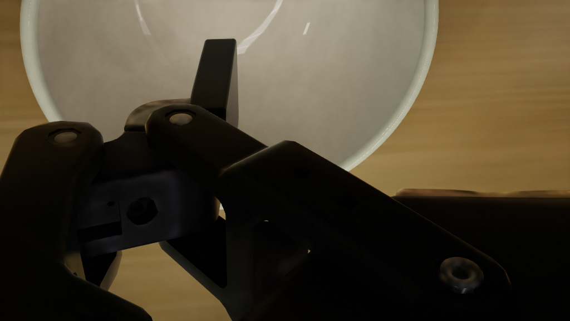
<question>Work out whether the spot at pixel [174, 54] or the spot at pixel [293, 232] is the more distant one.
(1) the spot at pixel [174, 54]
(2) the spot at pixel [293, 232]</question>
<answer>(1)</answer>
<question>depth from camera for the spot at pixel [453, 126]
(1) 32.3 cm
(2) 59.2 cm</question>
<answer>(1)</answer>
<question>From the camera, how far is the spot at pixel [554, 309]?
(1) 38.4 cm
(2) 84.4 cm
(3) 17.4 cm
(4) 7.9 cm</question>
<answer>(4)</answer>
<question>How far is it from the spot at pixel [174, 54] over to the spot at pixel [150, 103]?
(1) 13.5 cm
(2) 9.0 cm</question>
<answer>(1)</answer>
<question>what is distance of the spot at pixel [150, 103] to the camera
(1) 8.0 cm
(2) 13.0 cm</question>
<answer>(2)</answer>
<question>How far is the spot at pixel [102, 78] from me, looking through this camera?
(1) 12.6 cm
(2) 23.9 cm</question>
<answer>(2)</answer>
<question>The spot at pixel [554, 309] to the spot at pixel [293, 232], how far?
(1) 10.2 cm
(2) 17.9 cm
(3) 5.8 cm
(4) 3.3 cm</question>
<answer>(4)</answer>
